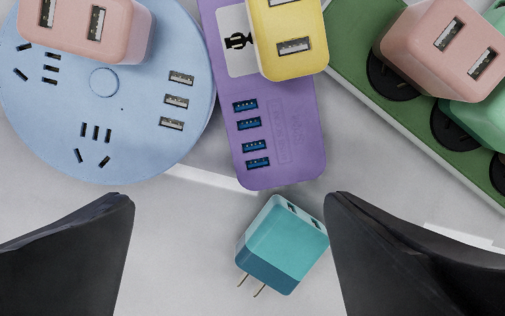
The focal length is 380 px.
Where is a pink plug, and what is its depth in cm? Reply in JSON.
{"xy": [444, 37], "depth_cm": 14.5}
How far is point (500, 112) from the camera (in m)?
0.15
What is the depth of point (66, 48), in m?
0.14
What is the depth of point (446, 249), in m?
0.09
